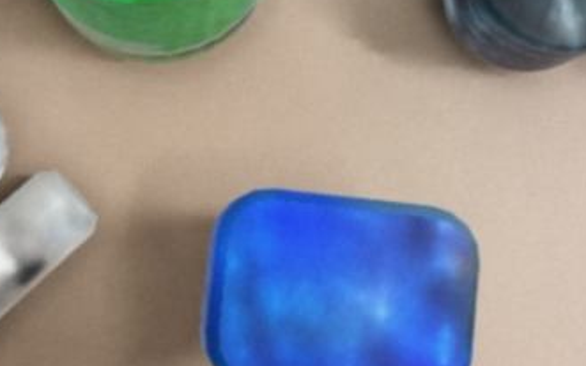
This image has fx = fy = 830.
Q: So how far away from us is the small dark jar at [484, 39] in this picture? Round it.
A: 0.28 m.
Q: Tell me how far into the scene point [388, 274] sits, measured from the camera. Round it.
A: 0.20 m.
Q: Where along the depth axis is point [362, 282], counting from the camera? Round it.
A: 0.20 m.
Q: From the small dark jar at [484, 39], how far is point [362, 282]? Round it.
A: 0.11 m.
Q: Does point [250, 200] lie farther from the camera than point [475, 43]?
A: No.
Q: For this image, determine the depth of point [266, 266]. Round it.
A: 0.20 m.
